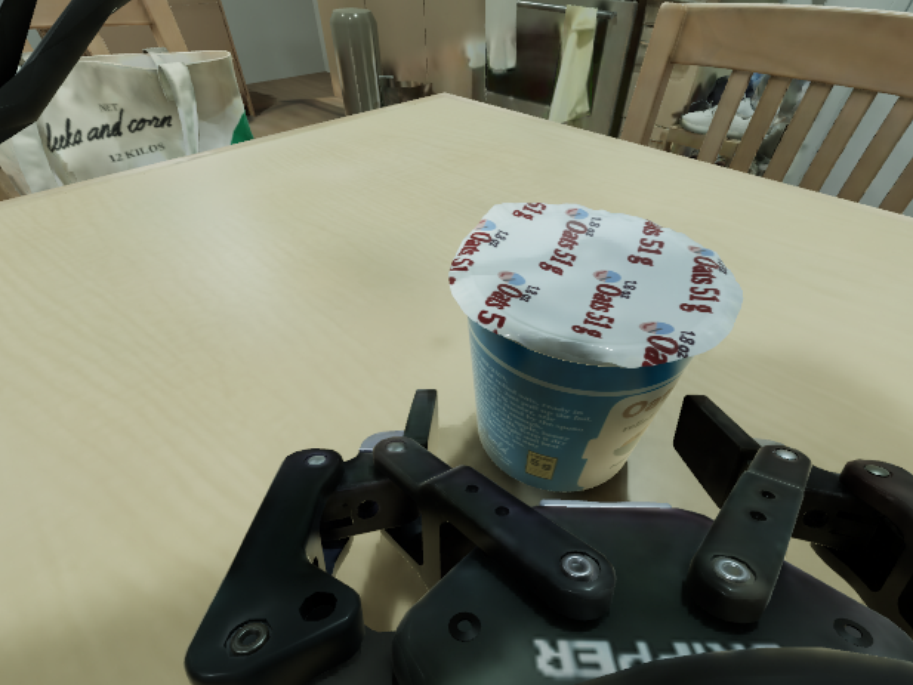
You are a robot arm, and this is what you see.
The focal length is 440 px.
What's the distance from the claw tips to point 206,207?
=> roughly 35.6 cm
how much to move the arm left or right and up or down so it lines up with point 844,292
=> Translate 21.9 cm right and 1.1 cm up.
How far is point 844,292 beyond where the jaws currently end, along the gripper axis?
=> Roughly 15.0 cm ahead of the tips.
How far are the tips of the gripper jaws from point 116,394?
=> I'd put it at 21.5 cm.
